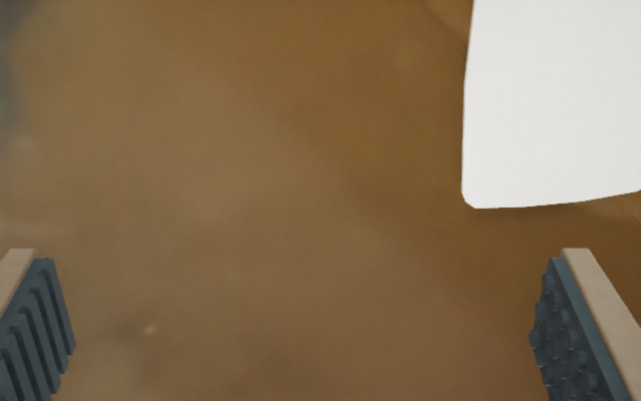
(1) Which one's nearer, the spot at (635, 55) or the spot at (55, 278)?
Solution: spot at (55, 278)
(2) Is the spot at (49, 333) less than 20 cm out from the lens? Yes or no?
Solution: Yes
(3) quick check: the spot at (35, 285) or the spot at (614, 151) closer to cam?
Solution: spot at (35, 285)
(4) what is distance of the spot at (568, 20) to the camera
Measure in centimetres. Leave out the unit.
Solution: 14.3
(5) Tell me the distance from the viewpoint to the spot at (616, 85). Measure in centimetres. Leave out the unit.
Solution: 15.1
(6) If I drew a straight line from the spot at (35, 285) to the spot at (635, 55), how long would it be (centimetres)? Leave out the unit.
Solution: 12.5
